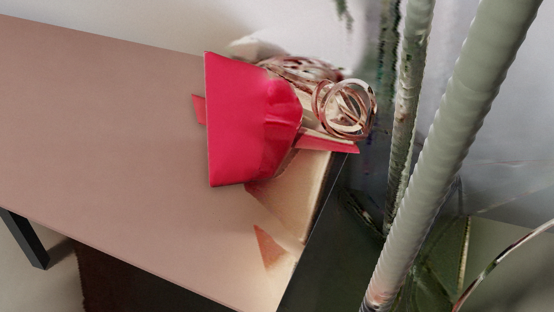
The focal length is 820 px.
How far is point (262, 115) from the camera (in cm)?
85.1
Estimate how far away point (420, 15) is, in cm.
69.8
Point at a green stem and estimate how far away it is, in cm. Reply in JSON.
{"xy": [415, 75], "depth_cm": 77.2}
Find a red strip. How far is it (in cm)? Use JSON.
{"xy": [316, 137], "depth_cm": 87.8}
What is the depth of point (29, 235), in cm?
97.8
